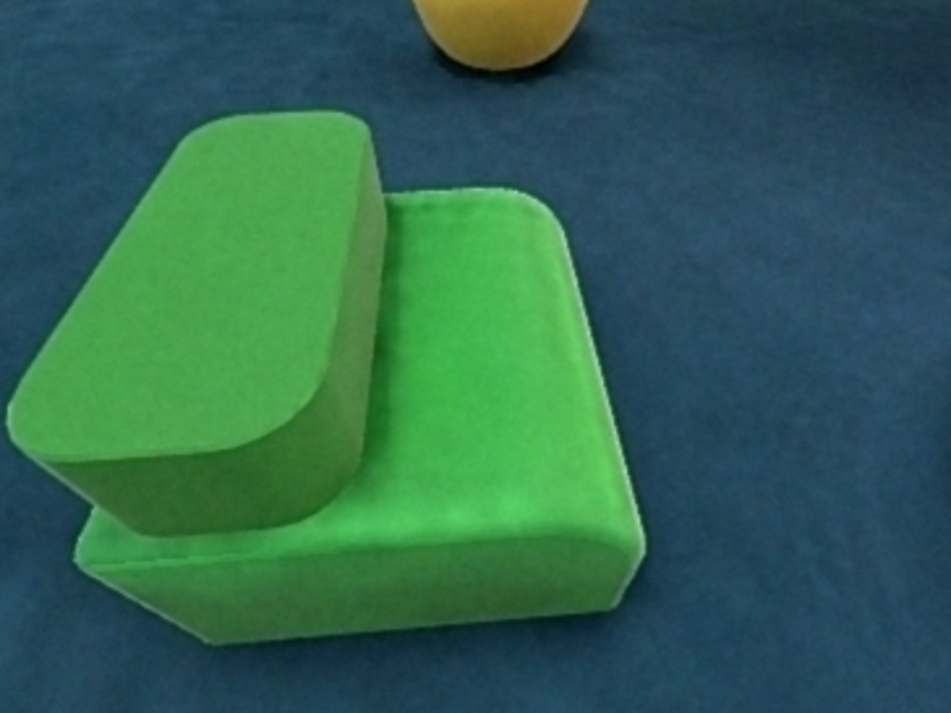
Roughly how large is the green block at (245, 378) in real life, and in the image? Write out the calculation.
True span ≈ 6.4 cm
Endpoints: (13, 399), (592, 348)
Apparent span = √((592 - 13)² + (399 - 348)²) = 581 px
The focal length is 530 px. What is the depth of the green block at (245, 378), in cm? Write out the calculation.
Distance = focal length · true span / apparent span = 530 · 6.4 / 581 = 5.8 cm
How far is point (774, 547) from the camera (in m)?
0.09
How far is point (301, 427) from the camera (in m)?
0.05
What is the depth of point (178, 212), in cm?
6.5
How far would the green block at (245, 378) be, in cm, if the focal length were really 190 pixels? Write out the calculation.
Distance = focal length · true span / apparent span = 190 · 6.4 / 581 = 2.1 cm
